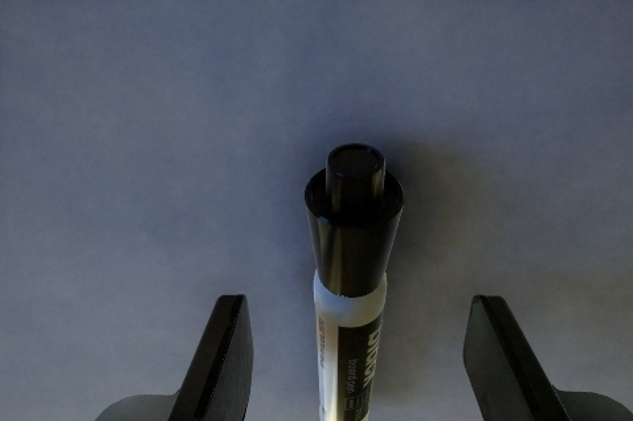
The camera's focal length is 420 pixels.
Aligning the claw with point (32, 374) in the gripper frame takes 4.7 in left and 2.0 in down.
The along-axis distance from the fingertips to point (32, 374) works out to 1.1 in.
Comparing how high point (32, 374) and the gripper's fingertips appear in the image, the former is lower.
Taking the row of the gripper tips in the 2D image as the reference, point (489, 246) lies above it.
